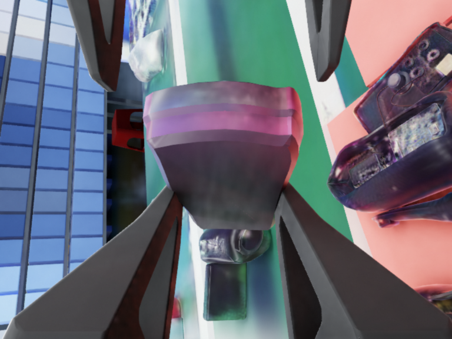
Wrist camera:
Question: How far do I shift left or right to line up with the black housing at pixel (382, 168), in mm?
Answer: Right: 112mm

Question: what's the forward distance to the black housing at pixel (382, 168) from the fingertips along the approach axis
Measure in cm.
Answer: 8.7cm

